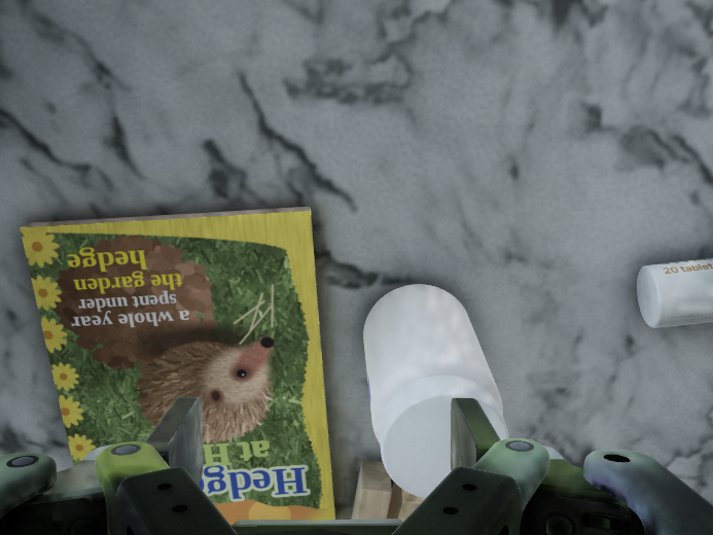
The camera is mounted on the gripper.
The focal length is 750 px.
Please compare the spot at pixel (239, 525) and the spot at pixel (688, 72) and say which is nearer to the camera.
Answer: spot at pixel (239, 525)
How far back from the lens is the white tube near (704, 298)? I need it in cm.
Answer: 33
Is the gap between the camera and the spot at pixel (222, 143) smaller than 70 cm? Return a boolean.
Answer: True
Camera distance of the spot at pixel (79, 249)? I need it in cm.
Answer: 33
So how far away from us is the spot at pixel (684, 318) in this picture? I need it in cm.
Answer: 34
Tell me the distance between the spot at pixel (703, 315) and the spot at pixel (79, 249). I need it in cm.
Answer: 28
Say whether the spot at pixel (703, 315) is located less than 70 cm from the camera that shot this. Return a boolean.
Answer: True
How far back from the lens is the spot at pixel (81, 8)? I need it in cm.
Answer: 30
